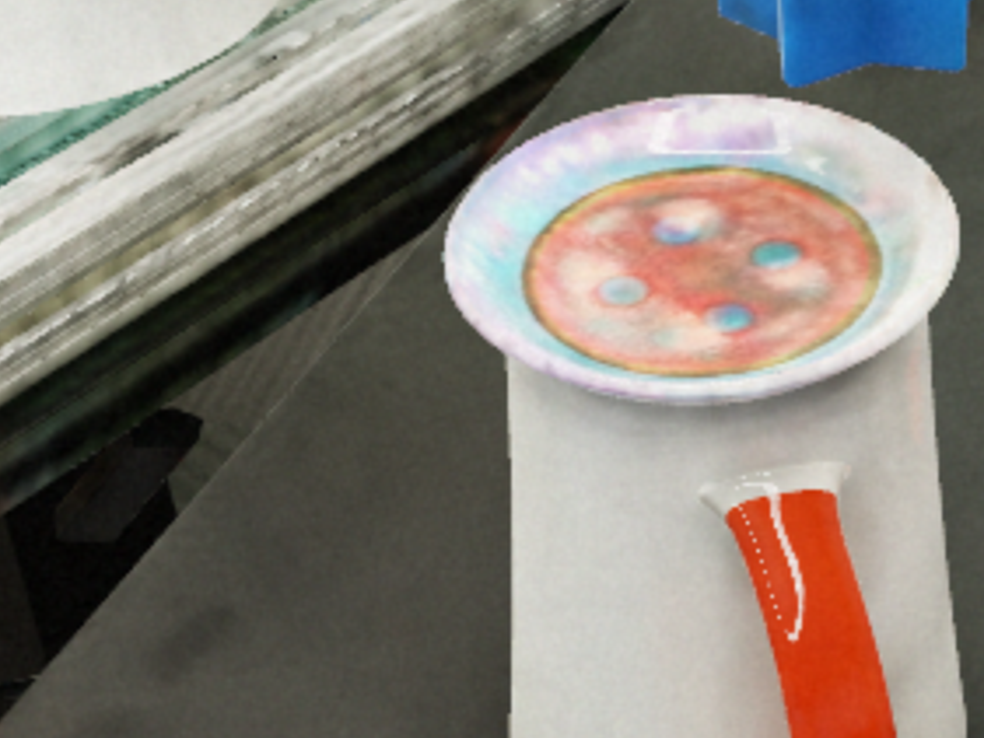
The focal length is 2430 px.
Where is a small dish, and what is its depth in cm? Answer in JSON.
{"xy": [583, 285], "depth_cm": 42.3}
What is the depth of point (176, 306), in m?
0.695
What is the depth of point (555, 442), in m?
0.416
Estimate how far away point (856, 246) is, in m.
0.422
